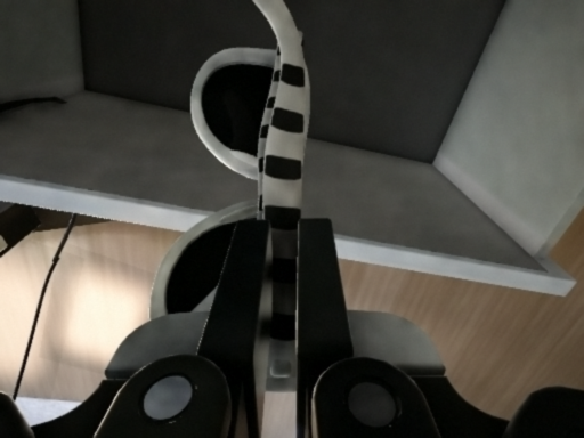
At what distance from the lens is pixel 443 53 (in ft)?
1.325

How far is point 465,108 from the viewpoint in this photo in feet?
1.374

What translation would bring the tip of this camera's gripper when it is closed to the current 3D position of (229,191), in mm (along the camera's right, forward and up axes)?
(-47, 188, 32)

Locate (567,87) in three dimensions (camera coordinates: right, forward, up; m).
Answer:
(0.230, 0.280, 0.110)

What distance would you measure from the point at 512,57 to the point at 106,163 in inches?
16.04

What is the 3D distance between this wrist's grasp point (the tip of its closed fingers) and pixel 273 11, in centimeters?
6.3

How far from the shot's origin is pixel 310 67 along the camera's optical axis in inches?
16.11

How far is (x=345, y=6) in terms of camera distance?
0.378 meters

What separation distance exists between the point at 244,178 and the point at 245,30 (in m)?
0.207

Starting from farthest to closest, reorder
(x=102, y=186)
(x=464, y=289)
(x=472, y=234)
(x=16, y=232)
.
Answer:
(x=464, y=289), (x=16, y=232), (x=472, y=234), (x=102, y=186)

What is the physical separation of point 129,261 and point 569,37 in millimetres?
766

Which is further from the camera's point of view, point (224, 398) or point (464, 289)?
point (464, 289)

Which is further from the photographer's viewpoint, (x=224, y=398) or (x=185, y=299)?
(x=185, y=299)

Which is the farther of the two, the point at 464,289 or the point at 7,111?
the point at 464,289

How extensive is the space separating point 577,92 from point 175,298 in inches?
13.39

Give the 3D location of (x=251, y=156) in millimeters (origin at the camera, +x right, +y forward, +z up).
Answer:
(-14, 114, 21)

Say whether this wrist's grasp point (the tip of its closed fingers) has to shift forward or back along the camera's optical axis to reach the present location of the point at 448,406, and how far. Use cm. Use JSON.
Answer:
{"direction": "back", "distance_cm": 4.1}

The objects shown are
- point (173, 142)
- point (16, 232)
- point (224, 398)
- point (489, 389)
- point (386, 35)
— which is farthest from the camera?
point (489, 389)

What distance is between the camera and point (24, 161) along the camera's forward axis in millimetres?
236

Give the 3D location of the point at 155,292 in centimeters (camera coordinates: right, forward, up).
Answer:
(-3.6, 8.9, -2.0)

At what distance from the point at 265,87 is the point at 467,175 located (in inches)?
13.46

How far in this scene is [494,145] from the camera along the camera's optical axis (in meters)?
0.355

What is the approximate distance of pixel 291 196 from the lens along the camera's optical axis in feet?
0.258

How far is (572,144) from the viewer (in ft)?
0.873

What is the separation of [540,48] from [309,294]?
393mm

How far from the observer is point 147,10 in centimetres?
37.7

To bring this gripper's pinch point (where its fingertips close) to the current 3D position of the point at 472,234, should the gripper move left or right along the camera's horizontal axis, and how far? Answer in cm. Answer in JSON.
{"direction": "right", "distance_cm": 16.3}
